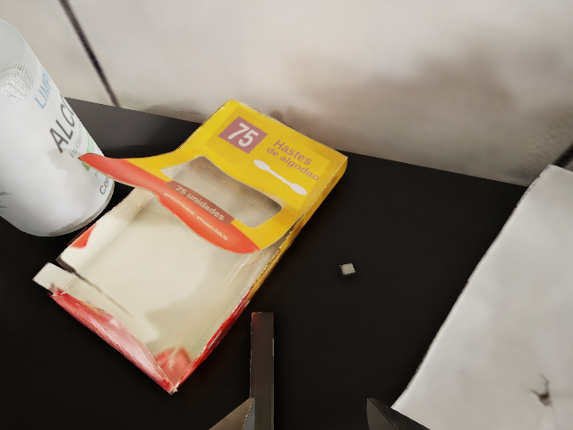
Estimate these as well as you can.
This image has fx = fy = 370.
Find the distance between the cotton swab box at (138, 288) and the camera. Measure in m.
About 0.188 meters from the camera.
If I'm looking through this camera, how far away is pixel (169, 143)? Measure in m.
Roughly 0.237 meters from the viewpoint.
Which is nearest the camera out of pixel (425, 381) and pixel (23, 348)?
I'd say pixel (425, 381).
